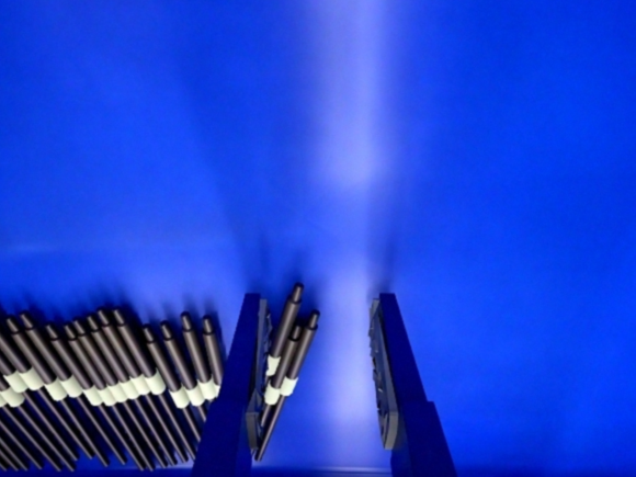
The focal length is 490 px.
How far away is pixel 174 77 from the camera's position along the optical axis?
114 mm

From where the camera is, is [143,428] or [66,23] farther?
[143,428]

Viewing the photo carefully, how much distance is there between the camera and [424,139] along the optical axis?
0.122m

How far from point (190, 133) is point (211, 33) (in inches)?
0.98

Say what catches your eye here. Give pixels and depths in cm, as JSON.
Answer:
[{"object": "pin", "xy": [101, 390], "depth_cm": 17.0}]

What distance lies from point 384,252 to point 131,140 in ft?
0.248

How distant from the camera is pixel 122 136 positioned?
4.81 inches

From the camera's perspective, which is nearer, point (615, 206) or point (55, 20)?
point (55, 20)

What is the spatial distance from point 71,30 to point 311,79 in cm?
5.4

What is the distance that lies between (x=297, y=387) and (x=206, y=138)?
0.102m

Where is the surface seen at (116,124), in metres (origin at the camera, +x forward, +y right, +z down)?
(0.120, -0.050, -0.028)

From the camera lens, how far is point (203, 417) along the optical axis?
0.180 meters

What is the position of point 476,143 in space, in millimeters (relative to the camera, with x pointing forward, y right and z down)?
(122, 40, -24)

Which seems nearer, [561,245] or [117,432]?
[561,245]

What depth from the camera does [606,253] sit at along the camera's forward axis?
14.1 cm

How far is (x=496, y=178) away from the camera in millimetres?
128

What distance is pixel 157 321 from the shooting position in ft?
0.530

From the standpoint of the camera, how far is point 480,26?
0.349 ft
